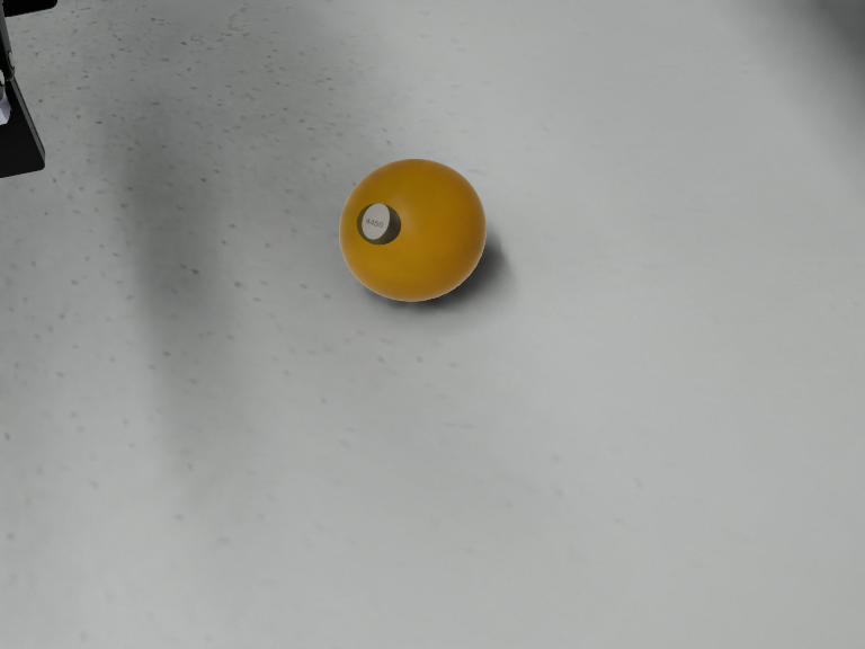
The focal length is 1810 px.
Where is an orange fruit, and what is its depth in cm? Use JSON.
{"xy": [398, 239], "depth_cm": 71.5}
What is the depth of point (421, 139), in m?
0.838
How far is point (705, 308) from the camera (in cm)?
75.2
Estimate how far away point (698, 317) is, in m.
0.748
